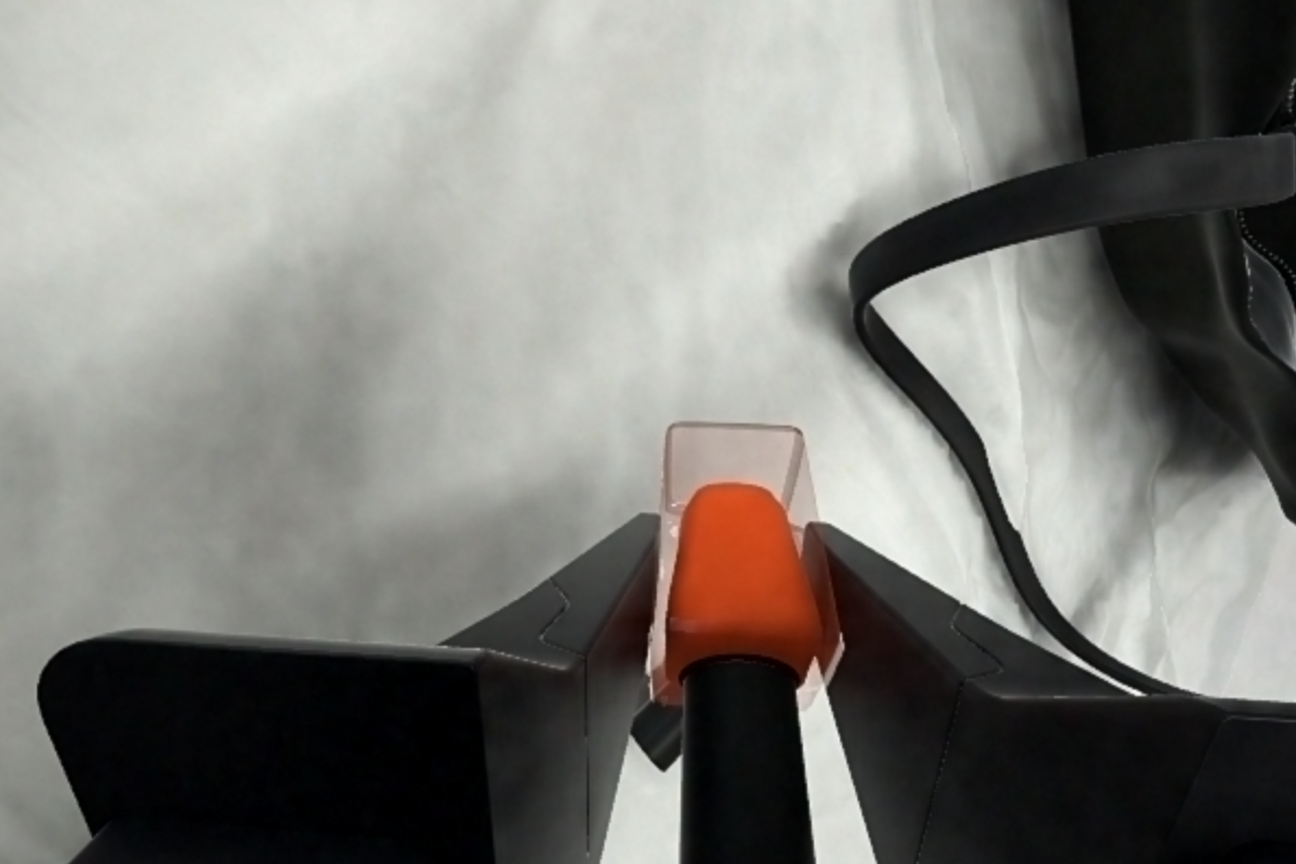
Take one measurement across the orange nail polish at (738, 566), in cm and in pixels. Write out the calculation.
Real span ≈ 2.6 cm
Edge pixels: (654, 562), (829, 571)
Span in pixels = sqrt((829 - 654)^2 + (571 - 562)^2) = 175 px
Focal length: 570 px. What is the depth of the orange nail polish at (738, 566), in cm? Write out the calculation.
Distance from the camera = focal length * real span / span in pixels = 570 * 2.6 / 175 = 8.5 cm
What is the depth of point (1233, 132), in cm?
15.1
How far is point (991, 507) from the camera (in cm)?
22.0
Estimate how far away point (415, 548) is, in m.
0.145
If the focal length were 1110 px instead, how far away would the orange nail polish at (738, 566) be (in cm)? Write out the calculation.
Distance from the camera = focal length * real span / span in pixels = 1110 * 2.6 / 175 = 16.5 cm
